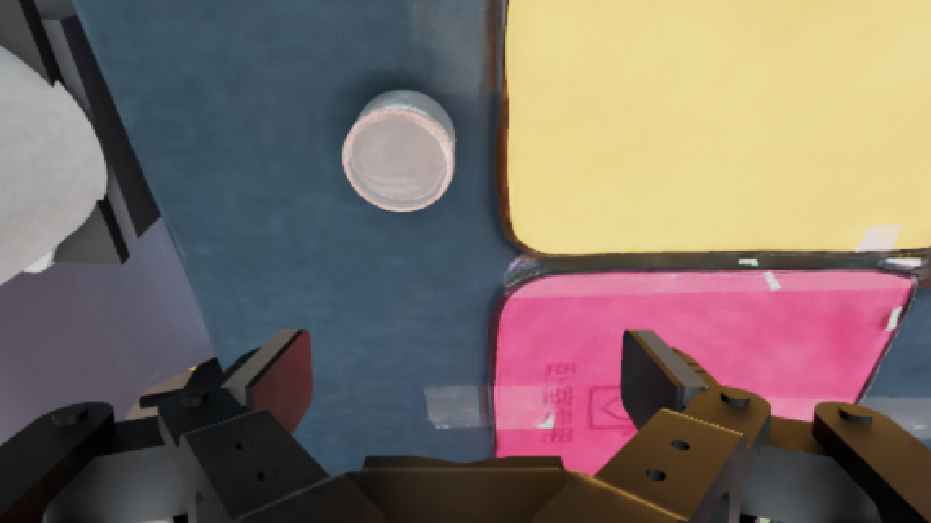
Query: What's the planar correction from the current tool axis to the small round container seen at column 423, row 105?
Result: left by 25 mm; up by 81 mm
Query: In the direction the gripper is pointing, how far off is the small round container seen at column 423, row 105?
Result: approximately 146 mm
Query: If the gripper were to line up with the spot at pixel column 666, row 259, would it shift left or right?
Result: right
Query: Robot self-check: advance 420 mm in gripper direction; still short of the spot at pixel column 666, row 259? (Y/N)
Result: N
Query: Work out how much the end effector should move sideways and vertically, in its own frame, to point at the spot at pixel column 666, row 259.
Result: right by 134 mm; down by 17 mm
